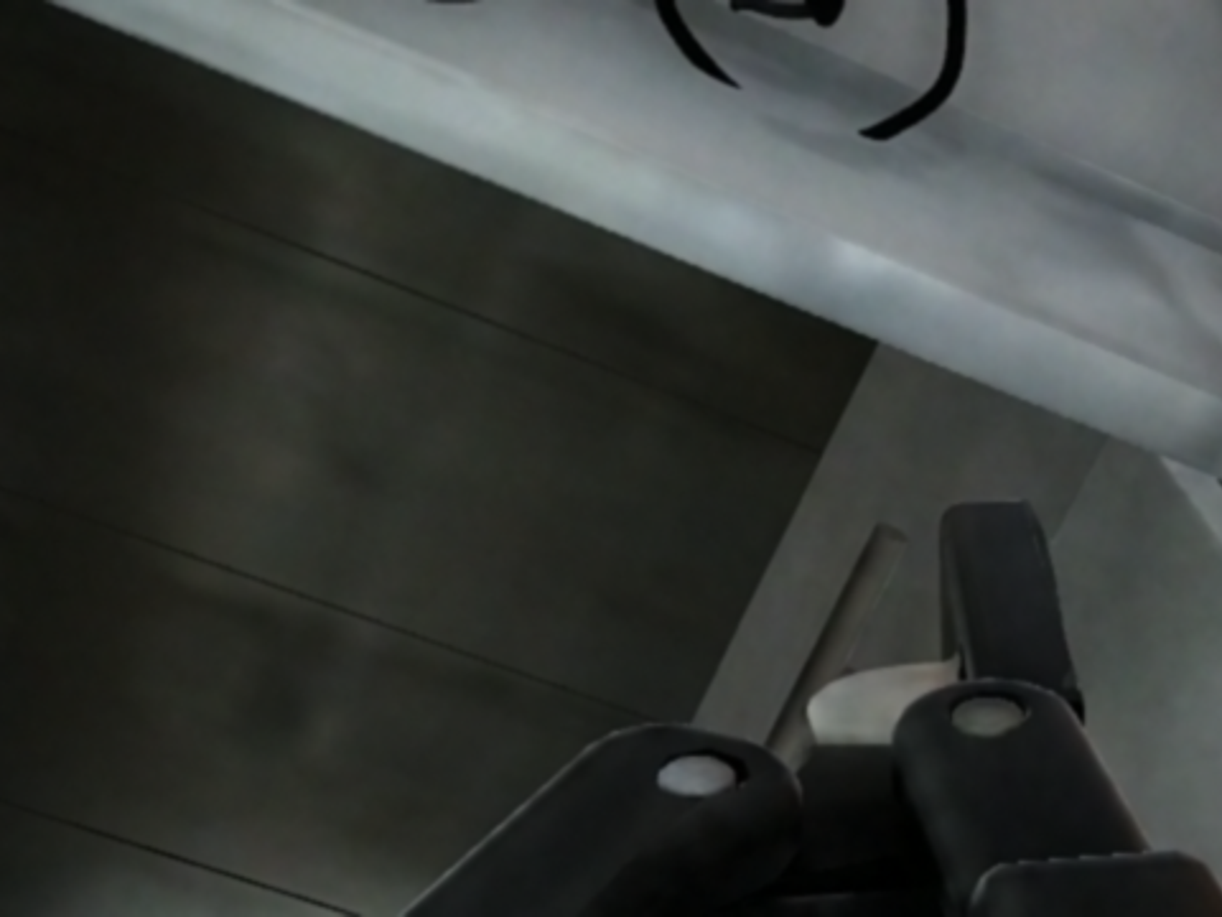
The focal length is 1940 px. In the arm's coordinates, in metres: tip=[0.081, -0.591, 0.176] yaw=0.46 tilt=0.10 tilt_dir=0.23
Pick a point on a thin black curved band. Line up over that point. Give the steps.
Thin black curved band: pixel (889, 131)
Going straight down, the gripper lands at: (837, 73)
Error right in the image ≈ 0.008 m
Error up in the image ≈ -0.008 m
Image right, in the arm's axes = (cos(yaw), sin(yaw)) = (cos(0.46), sin(0.46)) = (0.896, 0.444)
Image up, in the arm's axes = (-sin(yaw), cos(yaw)) = (-0.444, 0.896)
Move = error right × image right + error up × image up = 0.008 × (0.896, 0.444) + (-0.008) × (-0.444, 0.896) = (0.011, -0.004) m
Goal = tip + move = (0.081, -0.591) + (0.011, -0.004) = (0.092, -0.595) m
Distance to move = √(0.011² + (-0.004)²) = 0.012 m
Lined up before the move (within 0.02 m)? 0.012 < 0.02, so yes
